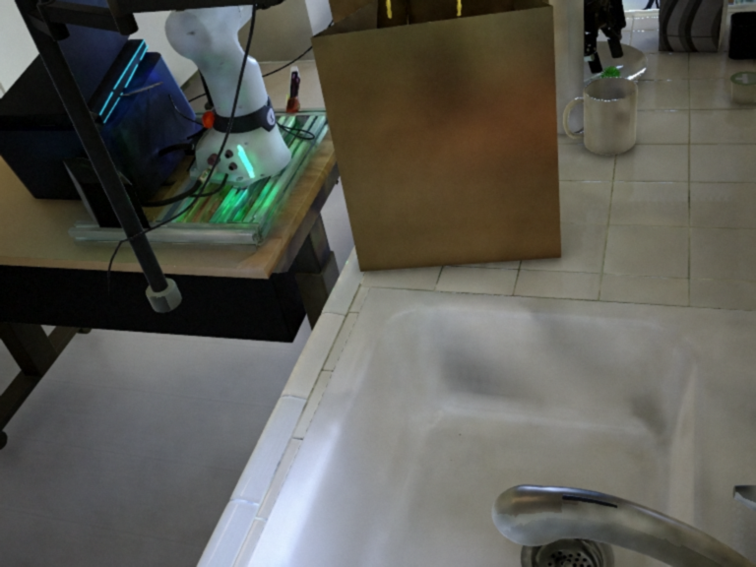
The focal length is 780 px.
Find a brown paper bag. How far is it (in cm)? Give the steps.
Position in the image: (469, 127)
Endpoints: (331, 136), (557, 129)
Size in pixels = sqrt((557 - 331)^2 + (136 - 129)^2) = 226 px
Real size: about 28.5 cm
Distance from the camera = focal length * real size / size in pixels = 780 * 28.5 / 226 = 98.4 cm
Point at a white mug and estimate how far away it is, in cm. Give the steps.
Position in the image: (599, 95)
Endpoints: (598, 153), (601, 77)
Size in pixels = sqrt((601 - 598)^2 + (153 - 77)^2) = 76 px
Real size: about 12.3 cm
Distance from the camera = focal length * real size / size in pixels = 780 * 12.3 / 76 = 126.2 cm
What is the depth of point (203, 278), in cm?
179.9
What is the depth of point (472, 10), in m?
1.05
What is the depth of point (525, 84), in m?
0.94
